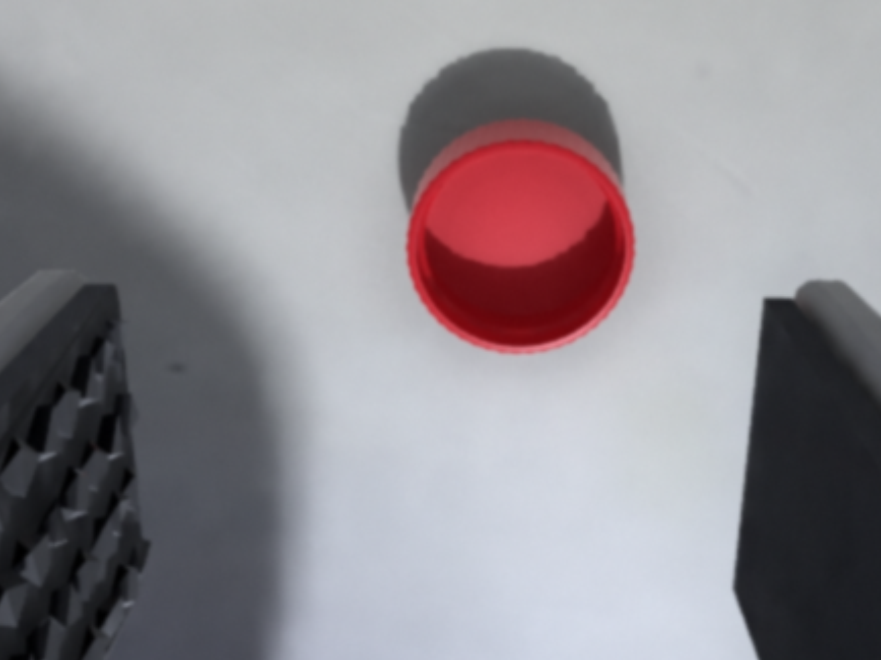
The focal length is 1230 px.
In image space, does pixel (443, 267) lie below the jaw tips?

no

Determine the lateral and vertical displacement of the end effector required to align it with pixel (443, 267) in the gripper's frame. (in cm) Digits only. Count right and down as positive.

[-0.2, 1.2]

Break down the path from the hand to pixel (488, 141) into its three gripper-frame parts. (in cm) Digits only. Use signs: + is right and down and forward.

[0.4, -0.8, 7.4]

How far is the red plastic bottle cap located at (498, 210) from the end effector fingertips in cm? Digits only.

8.3

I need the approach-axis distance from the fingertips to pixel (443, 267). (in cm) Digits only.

8.4

